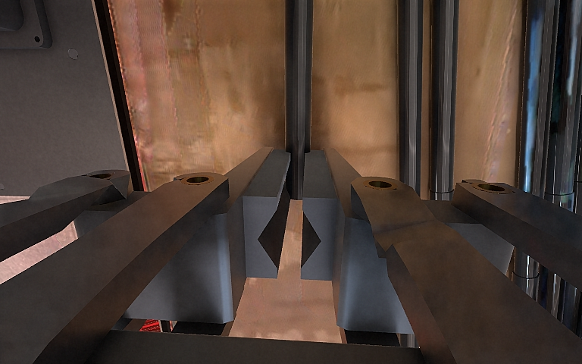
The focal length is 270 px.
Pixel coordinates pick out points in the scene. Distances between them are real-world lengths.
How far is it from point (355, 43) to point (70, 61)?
0.382 metres

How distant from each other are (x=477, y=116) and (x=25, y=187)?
0.541m

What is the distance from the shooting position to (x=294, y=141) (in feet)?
0.336

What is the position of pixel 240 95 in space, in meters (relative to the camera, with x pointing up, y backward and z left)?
(0.038, -0.120, 0.022)

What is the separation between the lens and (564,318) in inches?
5.34

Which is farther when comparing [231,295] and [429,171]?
[429,171]

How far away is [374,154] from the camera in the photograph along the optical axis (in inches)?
4.88

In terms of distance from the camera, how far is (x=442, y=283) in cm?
2.3

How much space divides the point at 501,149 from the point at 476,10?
0.192ft

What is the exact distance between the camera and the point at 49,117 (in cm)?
35.5

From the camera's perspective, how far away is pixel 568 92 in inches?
4.08

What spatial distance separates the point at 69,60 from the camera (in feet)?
1.087

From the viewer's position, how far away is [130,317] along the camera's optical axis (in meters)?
0.054

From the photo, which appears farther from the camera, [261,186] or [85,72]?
[85,72]

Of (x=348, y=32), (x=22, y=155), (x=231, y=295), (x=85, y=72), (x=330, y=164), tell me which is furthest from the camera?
(x=22, y=155)

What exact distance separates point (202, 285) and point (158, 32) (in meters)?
0.112

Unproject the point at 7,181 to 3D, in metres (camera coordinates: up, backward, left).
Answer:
(0.001, -0.388, 0.410)
